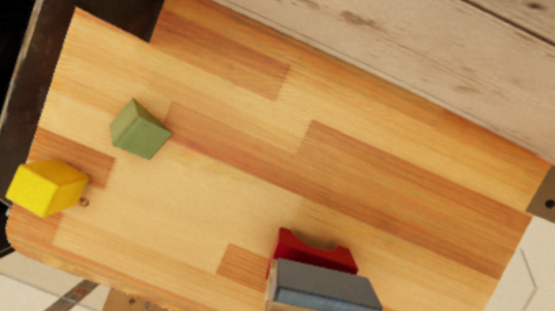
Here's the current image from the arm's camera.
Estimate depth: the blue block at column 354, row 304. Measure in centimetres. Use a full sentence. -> In camera coordinates, the blue block at column 354, row 304 has a depth of 14.4 centimetres.
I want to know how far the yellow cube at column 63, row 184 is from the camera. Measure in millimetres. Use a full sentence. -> From the lens, the yellow cube at column 63, row 184 is about 188 millimetres away.
